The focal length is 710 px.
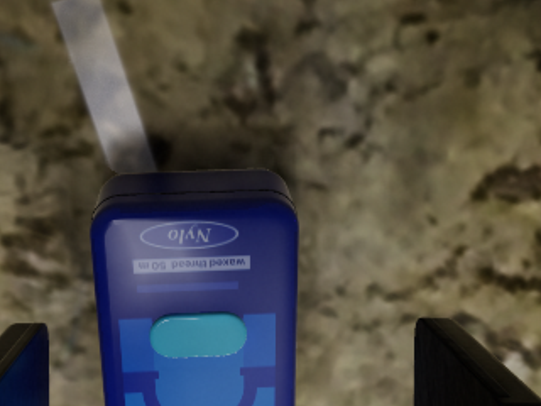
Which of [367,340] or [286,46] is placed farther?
[367,340]

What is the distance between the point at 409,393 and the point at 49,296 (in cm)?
8.6

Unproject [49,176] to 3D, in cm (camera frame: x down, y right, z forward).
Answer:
(-0.5, -4.5, 14.1)

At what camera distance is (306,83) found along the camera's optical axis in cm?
13.9

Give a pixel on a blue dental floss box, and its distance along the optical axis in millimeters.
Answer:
(208,384), 142 millimeters

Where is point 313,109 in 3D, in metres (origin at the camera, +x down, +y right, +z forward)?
(-0.019, 0.008, 0.141)

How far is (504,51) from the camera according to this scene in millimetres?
141

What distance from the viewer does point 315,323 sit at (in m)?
0.162

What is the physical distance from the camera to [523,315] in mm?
167

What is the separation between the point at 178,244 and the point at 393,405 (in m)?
0.075

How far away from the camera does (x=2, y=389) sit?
0.093m

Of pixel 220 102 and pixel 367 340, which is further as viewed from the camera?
pixel 367 340

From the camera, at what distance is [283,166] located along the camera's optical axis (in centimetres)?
14.6

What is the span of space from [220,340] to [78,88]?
5.5 centimetres

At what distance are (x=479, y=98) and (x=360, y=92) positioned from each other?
24mm

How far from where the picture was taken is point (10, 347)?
0.104 metres

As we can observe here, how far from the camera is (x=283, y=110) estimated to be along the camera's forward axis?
14.1 centimetres
